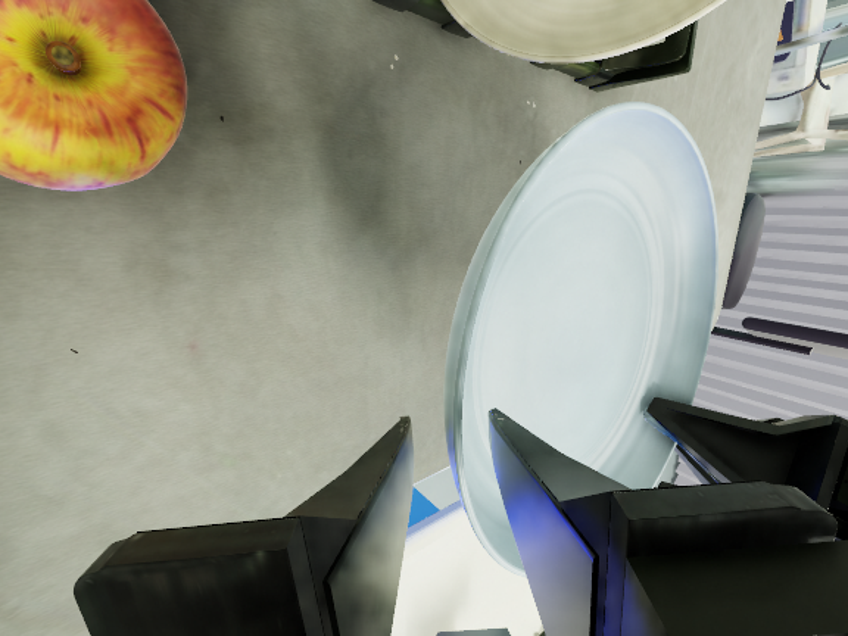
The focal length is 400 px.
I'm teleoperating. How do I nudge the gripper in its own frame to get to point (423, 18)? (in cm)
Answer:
0.8 cm to the left, 17.7 cm up, 16.5 cm forward
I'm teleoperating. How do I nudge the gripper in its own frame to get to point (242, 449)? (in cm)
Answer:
11.2 cm to the left, 6.2 cm down, 8.5 cm forward
